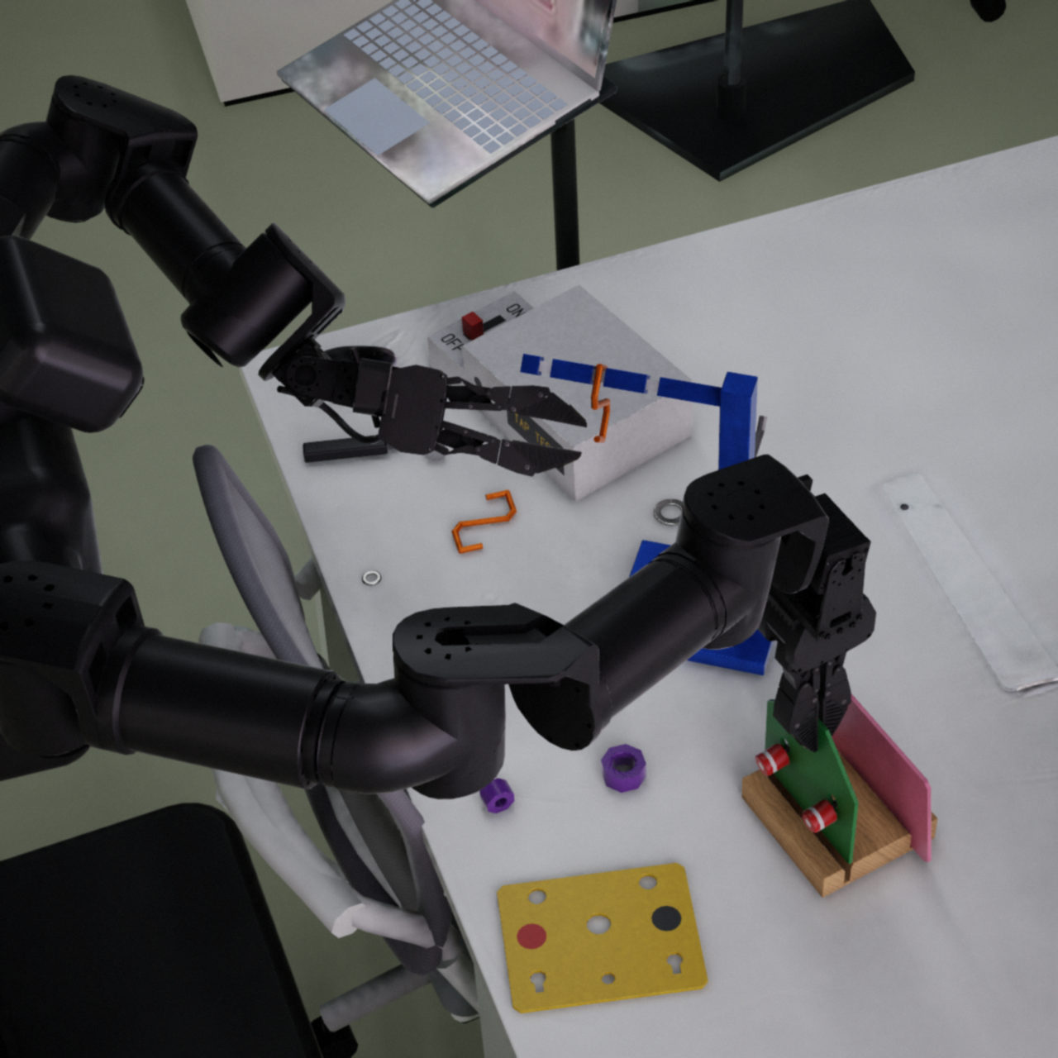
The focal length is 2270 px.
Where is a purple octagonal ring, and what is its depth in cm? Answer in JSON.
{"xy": [620, 755], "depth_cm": 211.4}
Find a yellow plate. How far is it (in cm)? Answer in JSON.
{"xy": [640, 955], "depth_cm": 198.2}
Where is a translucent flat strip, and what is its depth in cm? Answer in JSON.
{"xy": [955, 555], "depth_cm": 228.6}
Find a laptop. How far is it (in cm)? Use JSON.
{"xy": [466, 102], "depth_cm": 254.9}
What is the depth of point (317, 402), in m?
2.116
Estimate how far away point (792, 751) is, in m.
2.010
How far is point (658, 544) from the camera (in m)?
2.291
